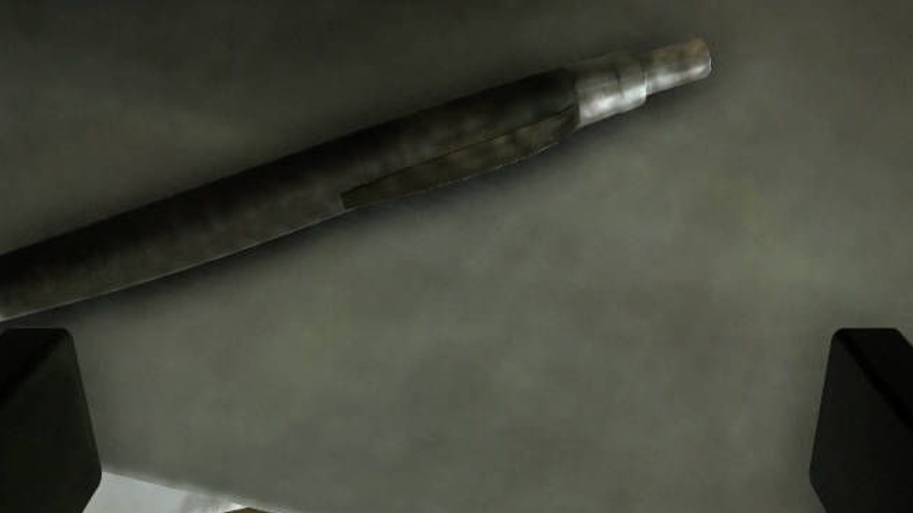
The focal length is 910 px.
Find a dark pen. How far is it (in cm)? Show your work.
Position in the image: (501, 113)
Opposite edges: (309, 145), (332, 215)
Apparent span = √((332 − 309)² + (215 − 145)²) = 74 px
Real span ≈ 1.1 cm
Depth = focal length × real span ÷ apparent span = 910 × 1.1 ÷ 74 = 13.5 cm
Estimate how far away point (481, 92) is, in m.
0.137
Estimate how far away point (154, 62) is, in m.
0.148
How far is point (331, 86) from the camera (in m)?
0.148
